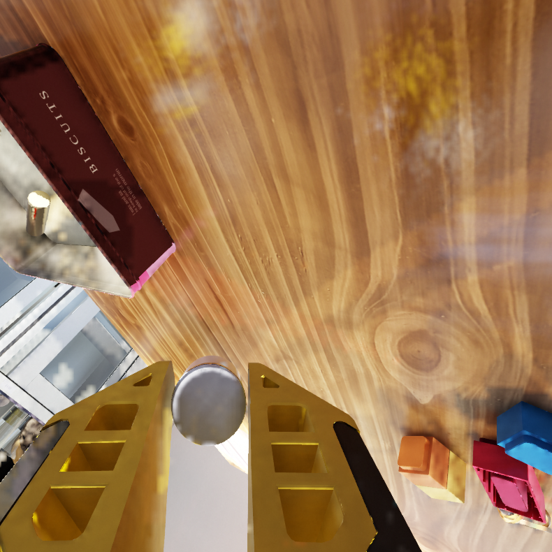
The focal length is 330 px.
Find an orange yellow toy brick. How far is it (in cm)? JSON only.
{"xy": [438, 469], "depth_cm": 27.6}
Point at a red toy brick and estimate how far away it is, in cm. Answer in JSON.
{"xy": [505, 484], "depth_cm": 24.0}
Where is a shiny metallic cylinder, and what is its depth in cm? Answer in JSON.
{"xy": [38, 198], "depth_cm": 35.0}
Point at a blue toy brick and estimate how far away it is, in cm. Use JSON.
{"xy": [515, 429], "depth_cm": 20.8}
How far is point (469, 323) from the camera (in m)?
0.194
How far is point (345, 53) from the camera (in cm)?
13.7
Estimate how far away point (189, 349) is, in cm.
45.5
